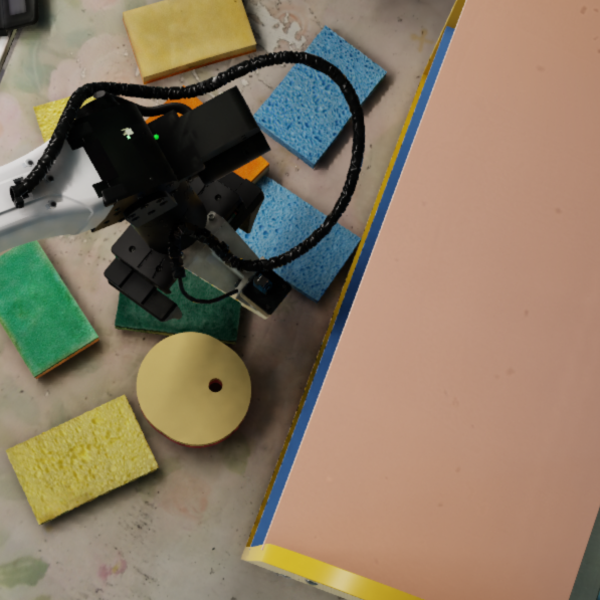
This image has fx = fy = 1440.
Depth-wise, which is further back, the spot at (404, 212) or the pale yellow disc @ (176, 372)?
The pale yellow disc @ (176, 372)
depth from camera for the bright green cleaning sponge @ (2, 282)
Approximately 1336 mm
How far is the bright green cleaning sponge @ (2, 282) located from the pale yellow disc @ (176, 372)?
Approximately 183 mm
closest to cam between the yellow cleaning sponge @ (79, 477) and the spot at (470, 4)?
The spot at (470, 4)
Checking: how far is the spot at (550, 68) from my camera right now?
Approximately 1000 mm
